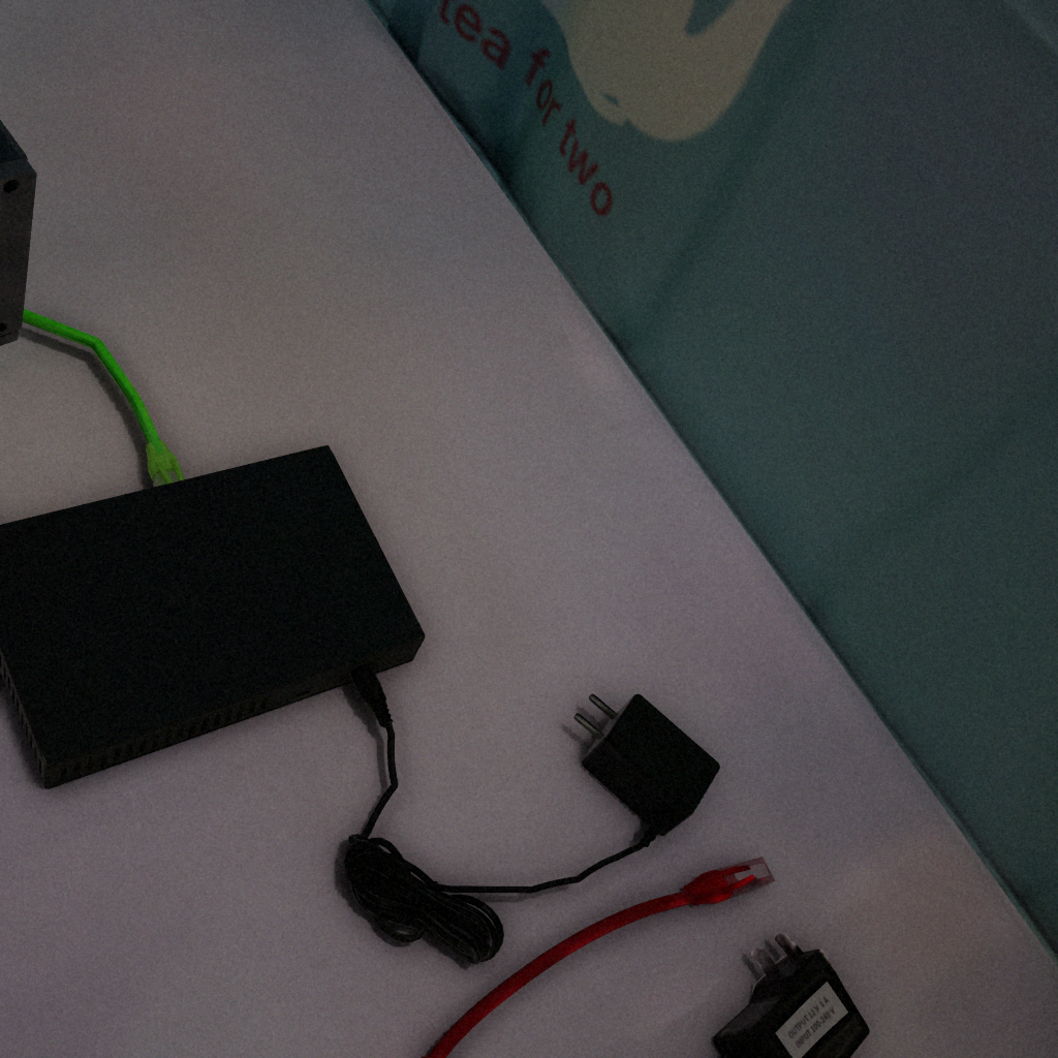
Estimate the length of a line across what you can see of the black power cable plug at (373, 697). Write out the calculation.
True size ≈ 2.7 cm
Opposite edges: (358, 666), (387, 724)
Size in pixels = √((387 - 358)² + (724 - 666)²) = 65 px
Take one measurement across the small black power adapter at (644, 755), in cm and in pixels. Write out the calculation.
True size ≈ 6.1 cm
Opposite edges: (604, 702), (690, 816)
Size in pixels = √((690 - 604)² + (816 - 702)²) = 143 px
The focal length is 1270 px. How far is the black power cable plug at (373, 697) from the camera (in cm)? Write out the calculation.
Distance = focal length · true size / size in pixels = 1270 · 2.7 / 65 = 52.8 cm
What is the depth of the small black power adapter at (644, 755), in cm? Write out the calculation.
Distance = focal length · true size / size in pixels = 1270 · 6.1 / 143 = 54.2 cm
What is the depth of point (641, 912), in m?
0.521
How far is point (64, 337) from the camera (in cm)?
56.1
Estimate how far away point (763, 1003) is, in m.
0.514
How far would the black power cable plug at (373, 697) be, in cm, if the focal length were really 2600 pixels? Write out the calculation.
Distance = focal length · true size / size in pixels = 2600 · 2.7 / 65 = 108.0 cm
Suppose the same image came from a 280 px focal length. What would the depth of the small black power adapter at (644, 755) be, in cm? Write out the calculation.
Distance = focal length · true size / size in pixels = 280 · 6.1 / 143 = 11.9 cm
